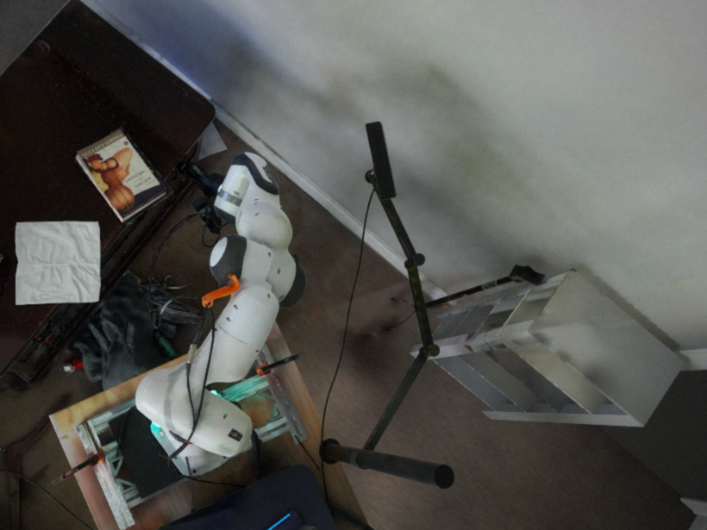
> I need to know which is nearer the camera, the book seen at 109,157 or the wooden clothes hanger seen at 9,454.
book
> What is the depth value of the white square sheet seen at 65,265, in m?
2.18
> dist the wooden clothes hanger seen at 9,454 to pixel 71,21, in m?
1.42
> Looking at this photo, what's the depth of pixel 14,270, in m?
2.16
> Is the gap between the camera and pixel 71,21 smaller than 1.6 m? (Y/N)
N
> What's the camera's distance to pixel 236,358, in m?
1.75
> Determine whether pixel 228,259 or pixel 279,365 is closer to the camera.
pixel 228,259
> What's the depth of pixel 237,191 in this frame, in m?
2.14
